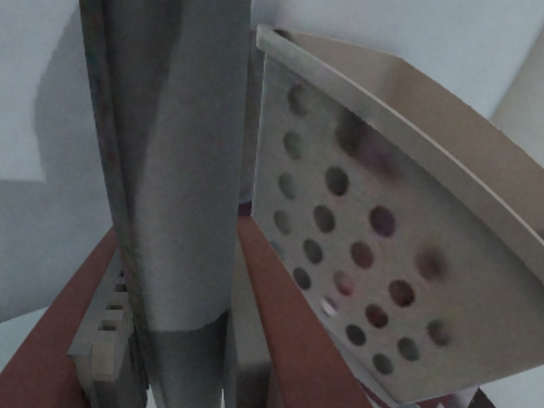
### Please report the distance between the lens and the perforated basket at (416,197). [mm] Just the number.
142

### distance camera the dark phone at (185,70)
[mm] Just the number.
24

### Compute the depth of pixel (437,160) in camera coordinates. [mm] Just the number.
128

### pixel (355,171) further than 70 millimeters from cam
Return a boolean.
true

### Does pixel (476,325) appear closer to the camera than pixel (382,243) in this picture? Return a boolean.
true

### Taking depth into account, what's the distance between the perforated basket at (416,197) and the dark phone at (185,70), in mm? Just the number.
132

